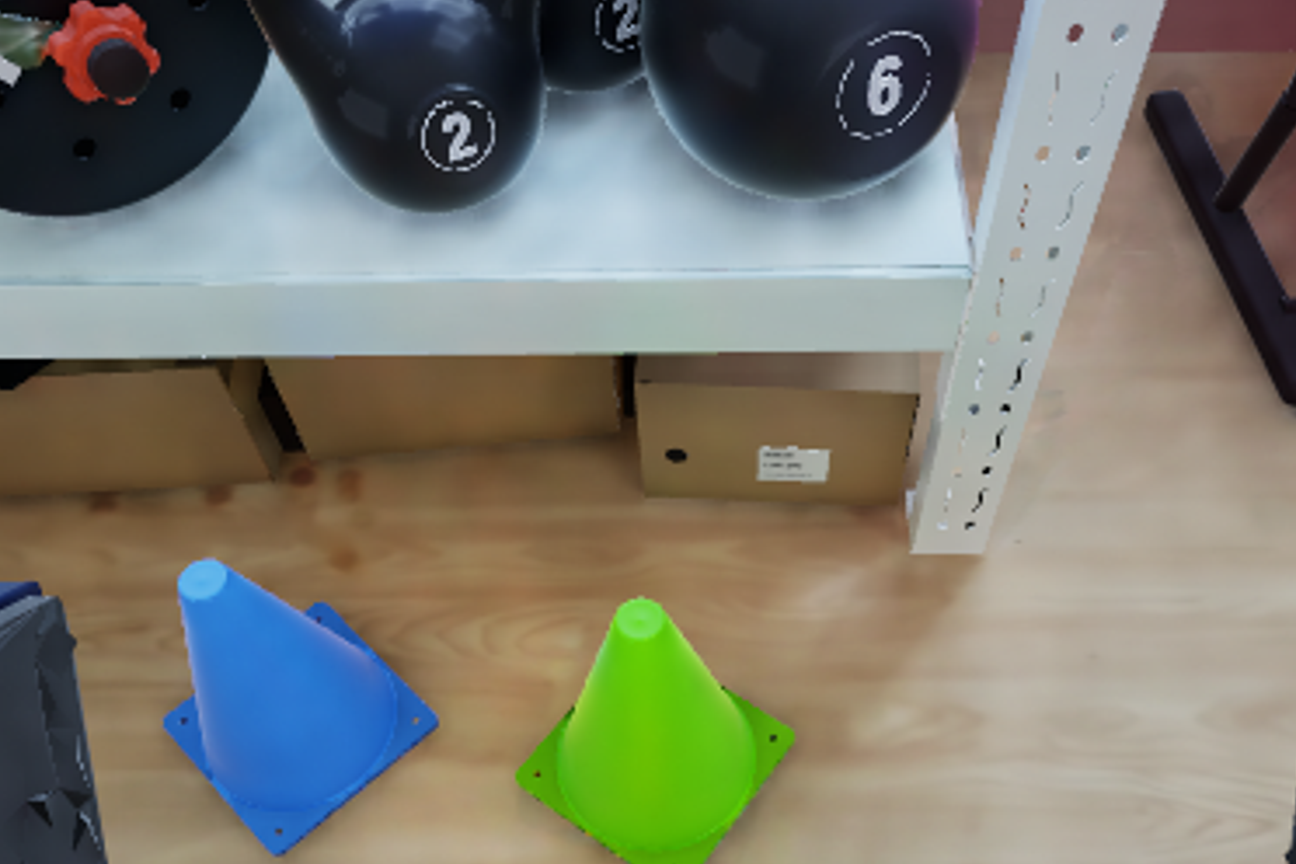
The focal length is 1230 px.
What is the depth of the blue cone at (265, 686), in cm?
76.6
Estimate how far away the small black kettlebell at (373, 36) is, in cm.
59.5
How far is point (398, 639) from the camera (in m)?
0.818
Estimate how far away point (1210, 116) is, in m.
1.067
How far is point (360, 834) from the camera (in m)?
0.750
